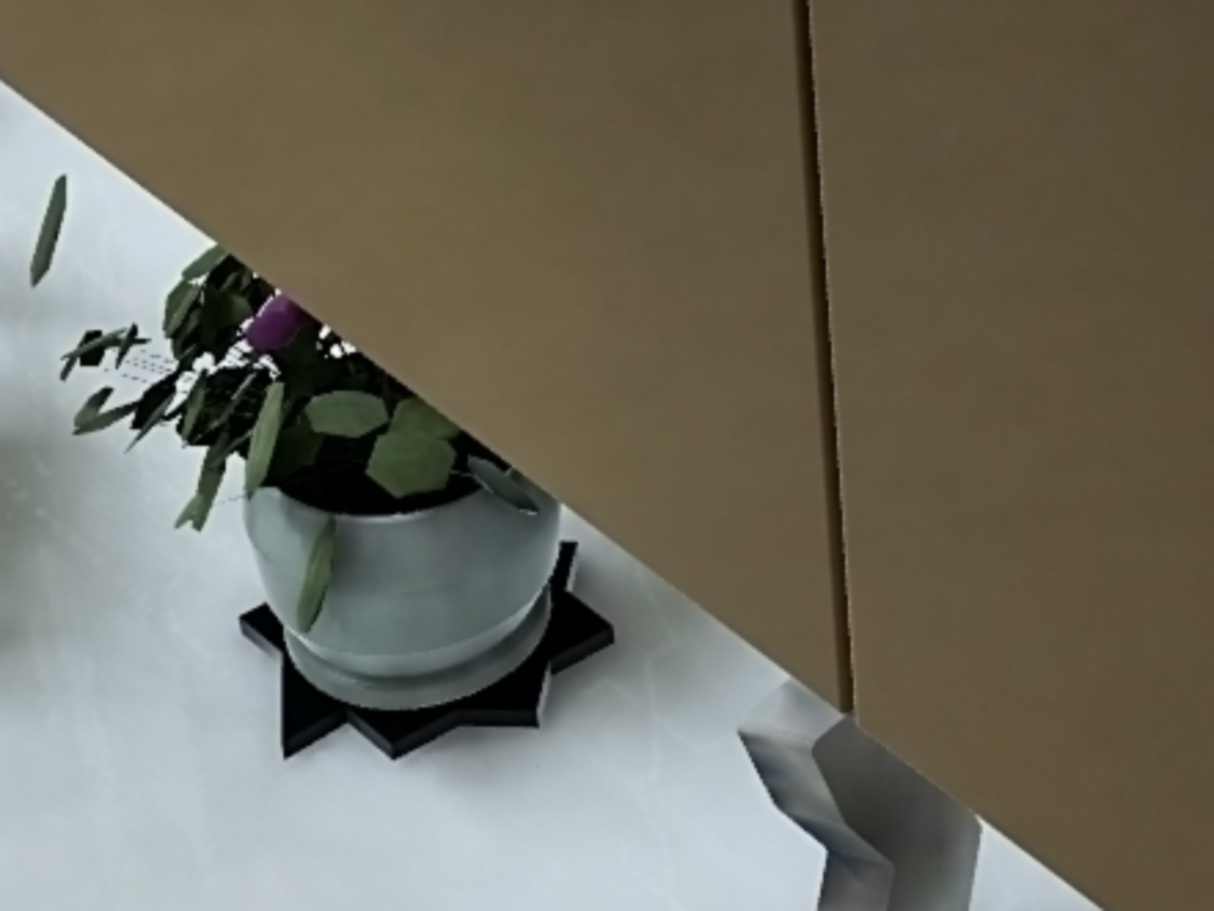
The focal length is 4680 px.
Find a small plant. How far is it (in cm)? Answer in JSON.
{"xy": [373, 483], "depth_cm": 176.4}
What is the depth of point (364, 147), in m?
1.15
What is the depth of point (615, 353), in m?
1.10
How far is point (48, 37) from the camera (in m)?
1.28
